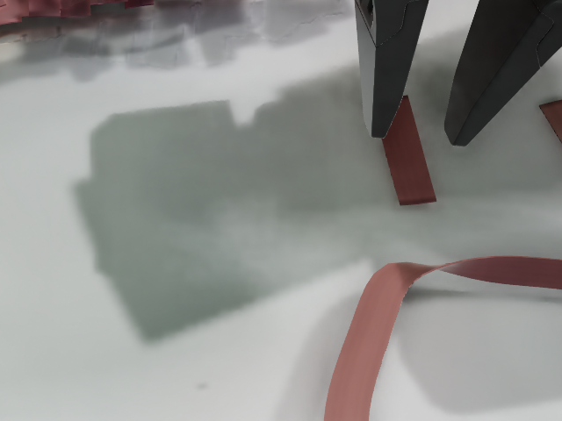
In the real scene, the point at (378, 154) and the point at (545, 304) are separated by seven centimetres, point to point.
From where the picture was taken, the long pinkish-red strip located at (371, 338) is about thirty-one centimetres away.
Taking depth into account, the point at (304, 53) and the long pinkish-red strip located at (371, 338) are twelve centimetres apart.
